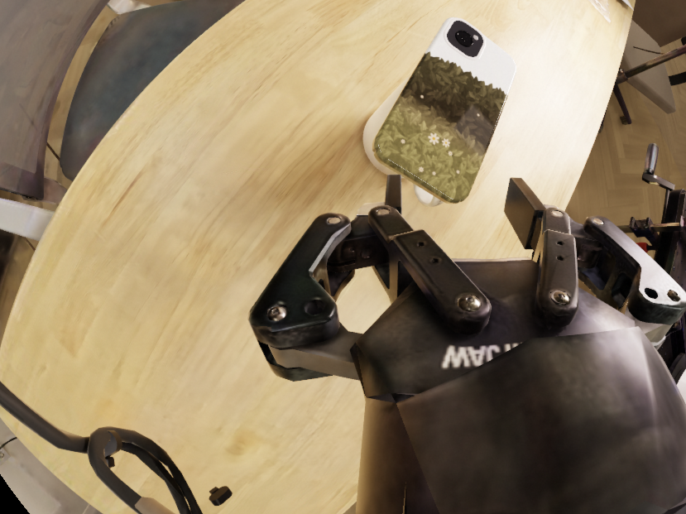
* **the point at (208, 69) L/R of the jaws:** left
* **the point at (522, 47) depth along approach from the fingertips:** 0.353m
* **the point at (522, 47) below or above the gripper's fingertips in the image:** above
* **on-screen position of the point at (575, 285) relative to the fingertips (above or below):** below
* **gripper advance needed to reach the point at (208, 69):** 0.171m
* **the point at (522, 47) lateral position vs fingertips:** 0.166m to the right
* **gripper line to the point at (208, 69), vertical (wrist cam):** 0.066m up
